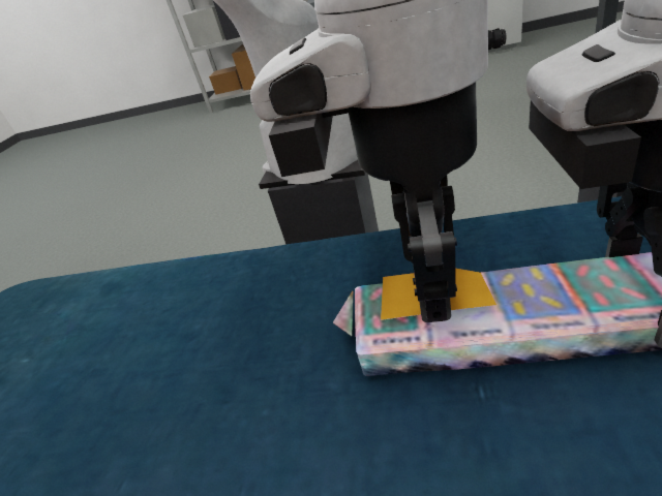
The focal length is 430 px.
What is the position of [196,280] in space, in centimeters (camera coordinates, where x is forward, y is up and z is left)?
(51.3, -3.9, 16.2)

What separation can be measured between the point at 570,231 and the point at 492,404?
0.736 ft

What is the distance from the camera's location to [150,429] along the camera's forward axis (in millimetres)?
353

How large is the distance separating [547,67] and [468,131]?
0.064m

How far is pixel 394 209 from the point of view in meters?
0.279

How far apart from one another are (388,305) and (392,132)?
0.157m

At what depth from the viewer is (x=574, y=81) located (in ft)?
0.729

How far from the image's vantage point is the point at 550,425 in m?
0.285

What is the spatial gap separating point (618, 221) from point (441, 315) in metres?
0.151

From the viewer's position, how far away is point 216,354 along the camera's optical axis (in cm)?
40.6

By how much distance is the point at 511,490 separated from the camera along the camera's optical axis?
25.9 centimetres

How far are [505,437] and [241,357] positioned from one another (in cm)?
23.0

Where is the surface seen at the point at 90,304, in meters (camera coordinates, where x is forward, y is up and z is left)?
(0.521, -0.069, 0.294)

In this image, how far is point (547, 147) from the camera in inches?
10.64

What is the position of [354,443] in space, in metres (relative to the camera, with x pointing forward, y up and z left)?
(0.305, -0.140, -0.017)

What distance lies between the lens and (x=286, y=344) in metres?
0.397

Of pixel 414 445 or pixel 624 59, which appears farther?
pixel 414 445

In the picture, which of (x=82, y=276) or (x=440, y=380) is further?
(x=82, y=276)

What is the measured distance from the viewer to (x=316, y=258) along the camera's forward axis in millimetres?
495

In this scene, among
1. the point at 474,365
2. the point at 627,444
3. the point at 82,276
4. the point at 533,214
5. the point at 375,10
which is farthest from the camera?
the point at 82,276

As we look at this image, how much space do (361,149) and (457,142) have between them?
0.182 ft

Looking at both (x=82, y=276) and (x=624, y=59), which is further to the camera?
(x=82, y=276)

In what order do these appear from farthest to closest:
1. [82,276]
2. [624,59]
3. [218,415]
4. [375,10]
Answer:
[82,276] > [218,415] > [624,59] > [375,10]
